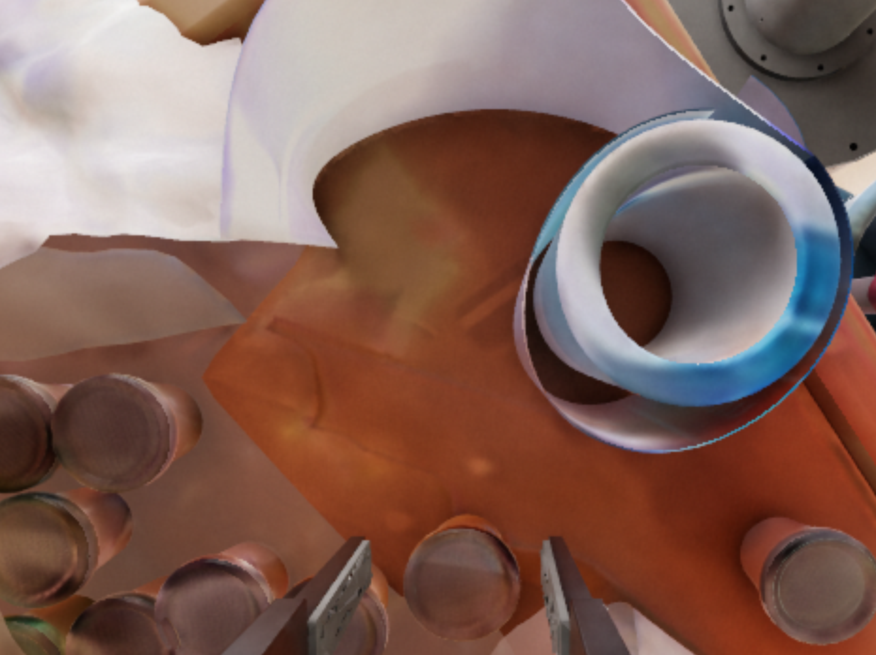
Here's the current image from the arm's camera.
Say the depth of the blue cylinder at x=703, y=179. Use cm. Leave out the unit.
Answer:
9.9
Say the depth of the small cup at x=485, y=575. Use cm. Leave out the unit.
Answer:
14.3
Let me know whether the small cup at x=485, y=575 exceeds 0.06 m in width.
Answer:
no
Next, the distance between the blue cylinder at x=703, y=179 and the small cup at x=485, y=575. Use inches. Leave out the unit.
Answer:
5.4
